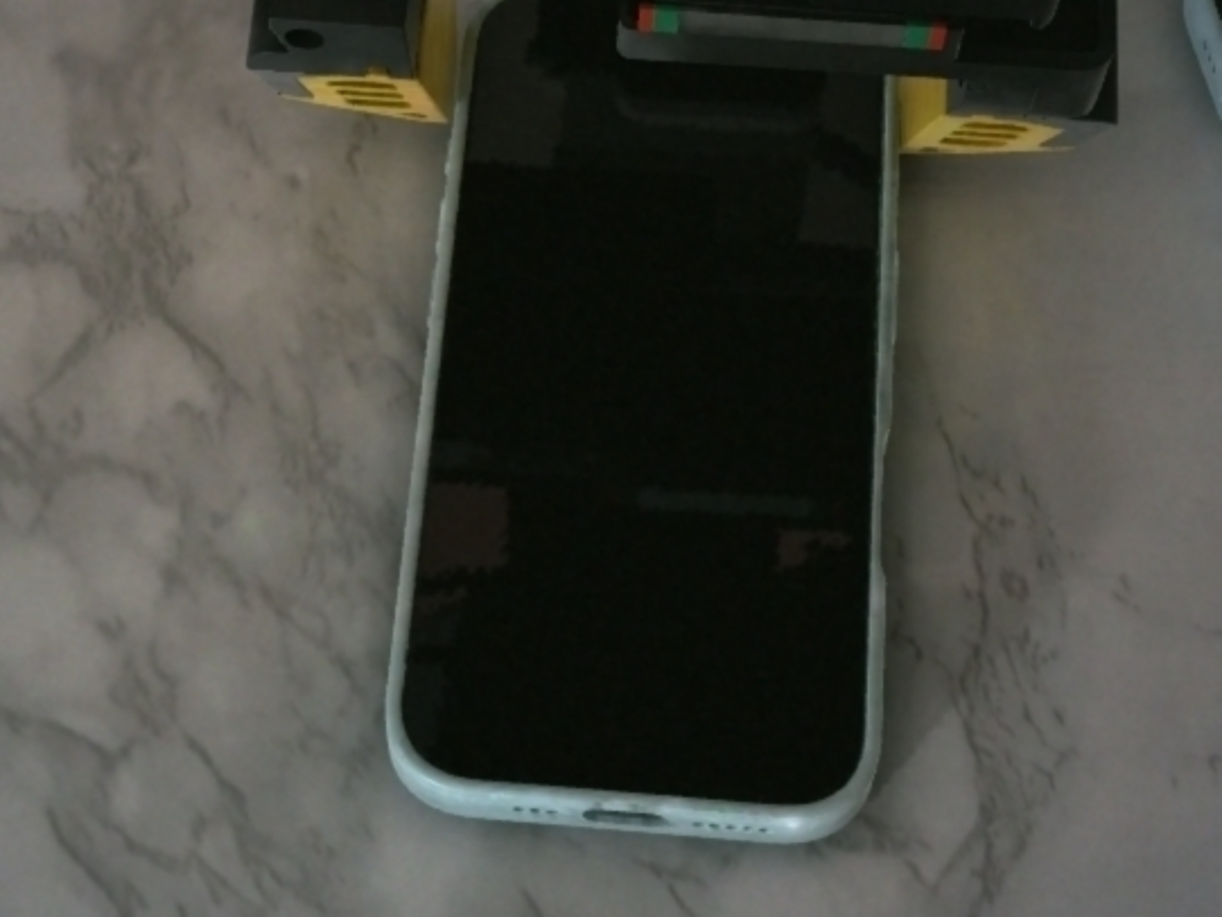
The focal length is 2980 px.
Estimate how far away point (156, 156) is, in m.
0.510
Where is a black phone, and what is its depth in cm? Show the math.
Position in the image: (631, 651)
Edge pixels: (438, 377), (876, 414)
Apparent span = √((876 − 438)² + (414 − 377)²) = 440 px
Real span ≈ 7.0 cm
Depth = focal length × real span ÷ apparent span = 2980 × 7.0 ÷ 440 = 47.4 cm
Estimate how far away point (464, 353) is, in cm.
47.7
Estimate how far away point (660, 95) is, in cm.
50.1
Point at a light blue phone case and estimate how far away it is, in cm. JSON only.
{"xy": [832, 816], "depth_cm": 44.0}
